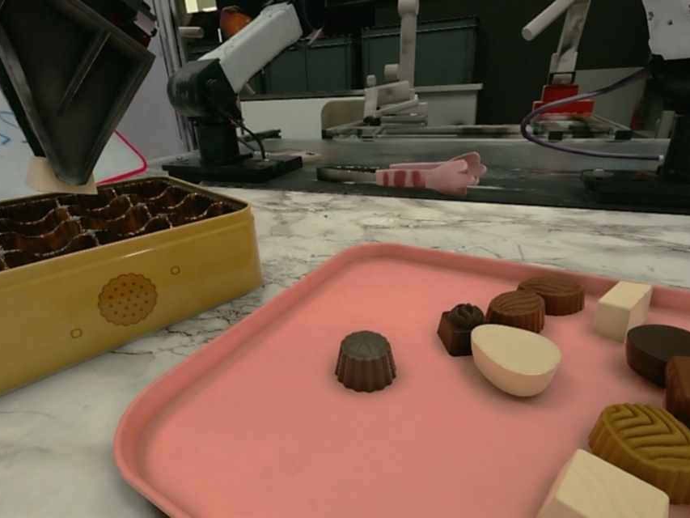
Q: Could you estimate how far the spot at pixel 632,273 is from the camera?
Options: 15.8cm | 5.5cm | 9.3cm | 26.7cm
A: 26.7cm
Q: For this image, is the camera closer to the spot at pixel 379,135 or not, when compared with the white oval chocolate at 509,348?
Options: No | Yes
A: No
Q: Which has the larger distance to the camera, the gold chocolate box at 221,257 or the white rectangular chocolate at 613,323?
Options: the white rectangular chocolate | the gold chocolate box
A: the gold chocolate box
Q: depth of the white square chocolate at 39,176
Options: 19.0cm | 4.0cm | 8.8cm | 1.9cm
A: 19.0cm
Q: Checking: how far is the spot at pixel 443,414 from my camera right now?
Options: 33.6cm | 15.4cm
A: 15.4cm
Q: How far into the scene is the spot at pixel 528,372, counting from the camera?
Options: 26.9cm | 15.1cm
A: 15.1cm
